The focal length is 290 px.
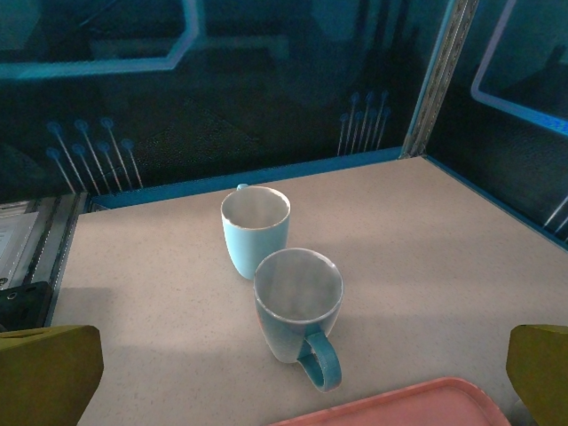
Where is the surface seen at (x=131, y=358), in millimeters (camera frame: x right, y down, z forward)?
(-159, 152, 301)

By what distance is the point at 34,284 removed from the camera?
351mm

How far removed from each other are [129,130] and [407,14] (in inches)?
21.44

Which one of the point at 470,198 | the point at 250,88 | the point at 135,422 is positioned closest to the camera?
the point at 135,422

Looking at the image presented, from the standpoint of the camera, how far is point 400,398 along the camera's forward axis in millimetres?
276

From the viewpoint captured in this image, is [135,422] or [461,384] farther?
[461,384]

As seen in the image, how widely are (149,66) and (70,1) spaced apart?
0.11 m

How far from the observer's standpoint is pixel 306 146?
632 mm

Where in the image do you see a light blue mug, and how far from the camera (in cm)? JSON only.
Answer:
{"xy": [253, 214], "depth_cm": 39.3}

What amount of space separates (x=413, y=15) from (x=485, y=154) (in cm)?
30.4

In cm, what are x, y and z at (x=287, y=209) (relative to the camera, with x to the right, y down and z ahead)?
(0.4, -0.5, 35.4)

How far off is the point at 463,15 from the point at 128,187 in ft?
2.32

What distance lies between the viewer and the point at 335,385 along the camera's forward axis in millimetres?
219

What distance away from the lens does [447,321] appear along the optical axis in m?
0.35

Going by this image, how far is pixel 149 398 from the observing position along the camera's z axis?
27.3 centimetres

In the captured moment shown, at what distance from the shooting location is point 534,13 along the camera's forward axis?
18.20 inches

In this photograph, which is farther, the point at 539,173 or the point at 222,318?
the point at 539,173

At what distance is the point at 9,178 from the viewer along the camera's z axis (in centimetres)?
46.7
